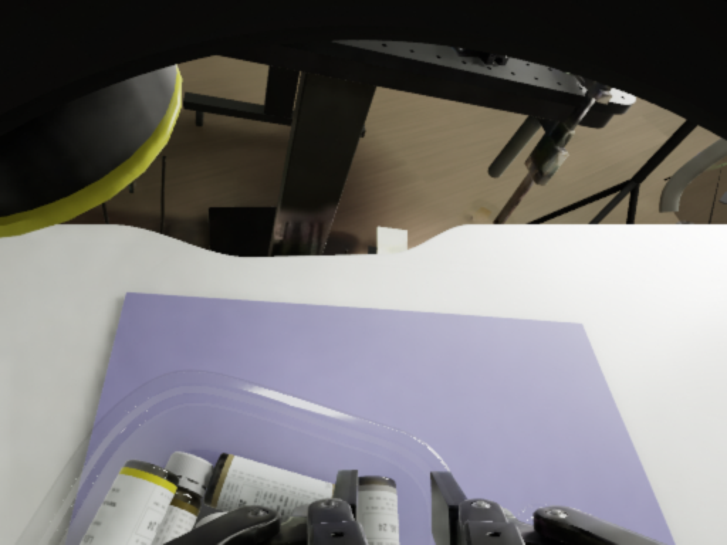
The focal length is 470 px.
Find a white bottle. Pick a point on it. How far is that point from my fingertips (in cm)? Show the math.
Where the fingertips would meet: at (394, 499), depth: about 17.1 cm
White bottle: at (141, 521), depth: about 17.8 cm
Ahead = object depth - fingertip depth = 17.8 - 17.1 = 0.7 cm
Right of the fingertips: about -9.5 cm
Down from the fingertips: about 1.2 cm
Total distance = sqrt(ahead^2 + right^2 + down^2) = sqrt(0.7^2 + (-9.5)^2 + 1.2^2) = 9.6 cm
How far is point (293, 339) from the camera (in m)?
0.29
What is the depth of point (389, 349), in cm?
30.9
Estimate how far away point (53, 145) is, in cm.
2.1
